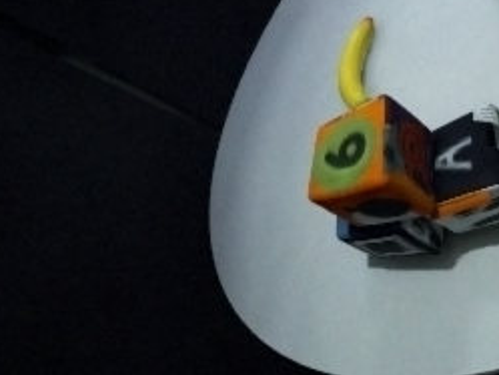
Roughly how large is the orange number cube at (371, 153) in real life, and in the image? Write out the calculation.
Physical span ≈ 10.5 cm
Edges: (371, 100), (371, 224)
Span in the image = 224 - 100 = 124 px
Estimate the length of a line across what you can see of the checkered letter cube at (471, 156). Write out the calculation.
Physical span ≈ 9.9 cm
Edges: (461, 116), (488, 224)
Span in the image = √((488 - 461)² + (224 - 116)²) = 111 px
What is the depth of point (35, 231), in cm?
84.6
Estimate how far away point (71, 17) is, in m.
0.976
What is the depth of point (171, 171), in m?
1.073
